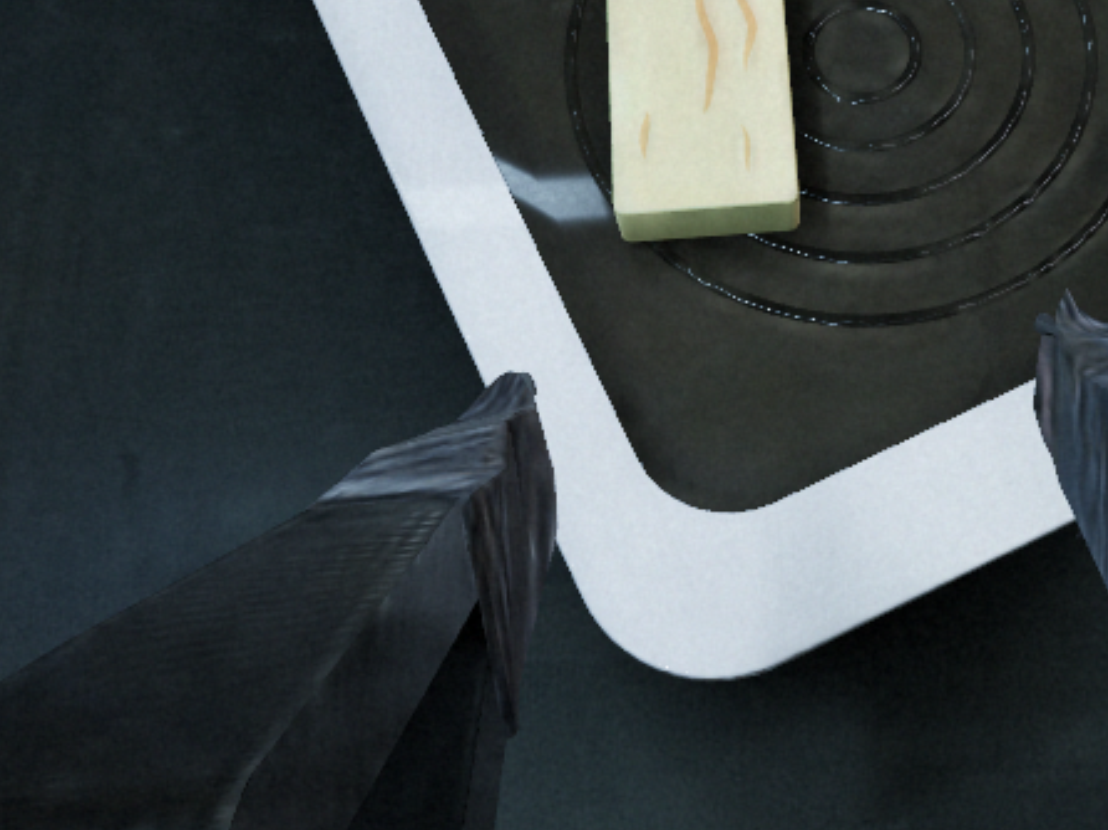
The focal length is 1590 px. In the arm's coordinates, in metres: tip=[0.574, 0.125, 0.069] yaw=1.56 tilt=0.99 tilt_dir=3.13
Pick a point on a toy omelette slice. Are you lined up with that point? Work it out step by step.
Toy omelette slice: at (716, 140)
Going straight down, the gripper lands at: (796, 548)
Offset right in the image ≈ -0.007 m
Offset up in the image ≈ 0.056 m
Image right, in the arm's axes = (cos(yaw), sin(yaw)) = (cos(1.56), sin(1.56)) = (0.011, 1.000)
Image up, in the arm's axes = (-sin(yaw), cos(yaw)) = (-1.000, 0.011)
Move = offset right · image right + offset up · image up = -0.007 · (0.011, 1.000) + 0.056 · (-1.000, 0.011) = (-0.056, -0.006) m
Target = tip + move = (0.574, 0.125) + (-0.056, -0.006) = (0.518, 0.119) m
Length of the move = √((-0.056)² + (-0.006)²) = 0.056 m
Lined up (within 0.02 m)? 0.056 ≥ 0.02, so no
